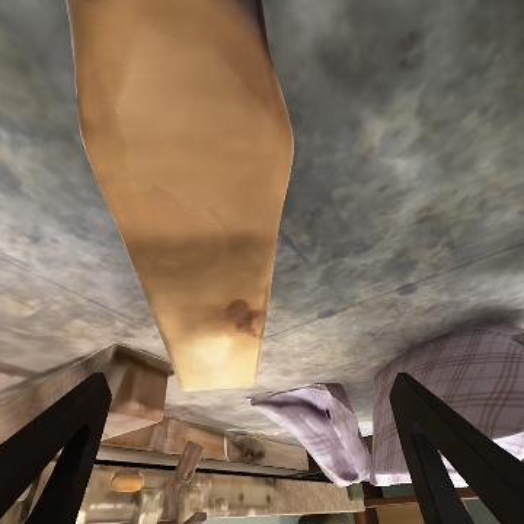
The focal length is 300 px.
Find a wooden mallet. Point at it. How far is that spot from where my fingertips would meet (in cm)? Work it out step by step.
Where the fingertips would meet: pixel (250, 385), depth ≈ 10.6 cm
Wooden mallet: pixel (171, 157), depth ≈ 7.8 cm
Forward = object depth - fingertip depth = 7.8 - 10.6 = -2.8 cm
Right of the fingertips ≈ -2.0 cm
Down from the fingertips ≈ -7.0 cm
Total distance = √(forward² + right² + down²) = √((-2.8)² + (-2.0)² + (-7.0)²) = 7.8 cm
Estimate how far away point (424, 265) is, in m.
0.223
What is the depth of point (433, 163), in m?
0.158
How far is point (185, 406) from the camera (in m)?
0.449
